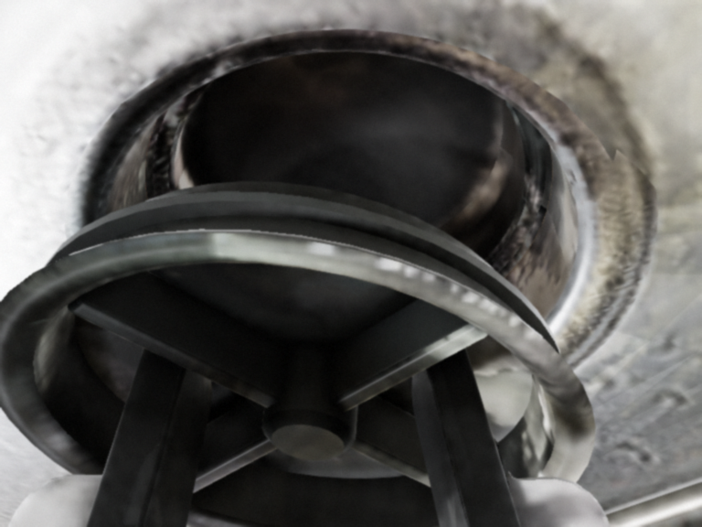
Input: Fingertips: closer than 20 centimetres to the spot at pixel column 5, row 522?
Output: Yes
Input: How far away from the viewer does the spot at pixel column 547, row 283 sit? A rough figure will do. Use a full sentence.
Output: The spot at pixel column 547, row 283 appears at a camera distance of 15 centimetres.
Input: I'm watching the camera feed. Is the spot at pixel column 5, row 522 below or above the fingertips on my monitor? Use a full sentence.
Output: In the shot, the spot at pixel column 5, row 522 is below the fingertips.
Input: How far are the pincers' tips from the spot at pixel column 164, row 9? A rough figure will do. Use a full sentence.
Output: The distance separating the spot at pixel column 164, row 9 from the fingertips is 6 centimetres.
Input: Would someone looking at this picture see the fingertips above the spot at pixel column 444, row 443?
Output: Yes.
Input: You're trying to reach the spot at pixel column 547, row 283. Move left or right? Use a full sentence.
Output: To bring the tool in line with the spot at pixel column 547, row 283, nudge it right.
